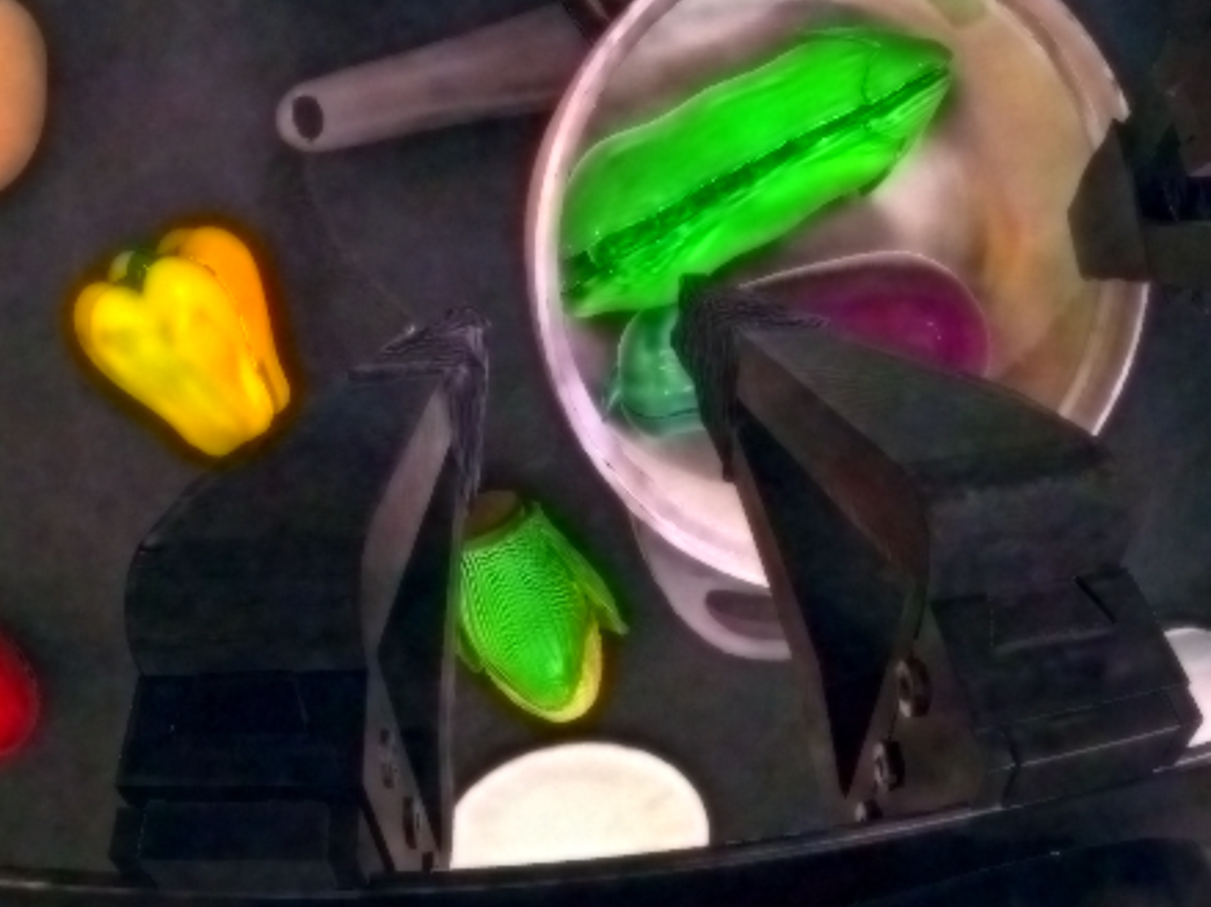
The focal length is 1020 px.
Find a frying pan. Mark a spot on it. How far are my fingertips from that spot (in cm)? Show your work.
Where the fingertips would meet: at (578, 312), depth ≈ 15.0 cm
Frying pan: at (431, 95), depth ≈ 25.2 cm
Forward = object depth - fingertip depth = 25.2 - 15.0 = 10.2 cm
Right of the fingertips ≈ -3.7 cm
Down from the fingertips ≈ -6.4 cm
Distance = √(forward² + right² + down²) = √(10.2² + (-3.7)² + (-6.4)²) = 12.6 cm
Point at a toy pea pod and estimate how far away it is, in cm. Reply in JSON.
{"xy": [845, 78], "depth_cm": 18.3}
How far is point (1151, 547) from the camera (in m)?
0.370
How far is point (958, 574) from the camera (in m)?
0.076
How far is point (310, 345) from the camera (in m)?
0.299
